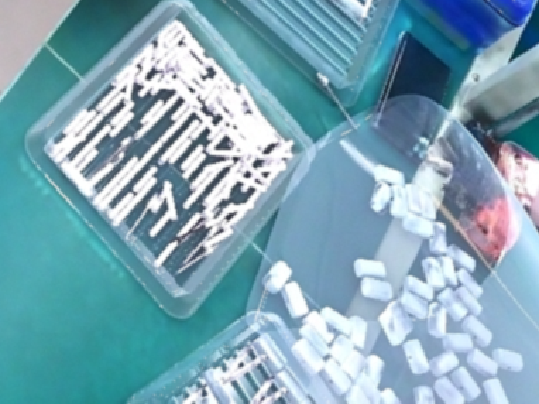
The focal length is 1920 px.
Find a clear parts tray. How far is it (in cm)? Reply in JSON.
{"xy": [199, 276], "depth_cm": 177.1}
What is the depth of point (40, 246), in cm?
169.6
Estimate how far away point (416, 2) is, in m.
2.177
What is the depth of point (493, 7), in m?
2.158
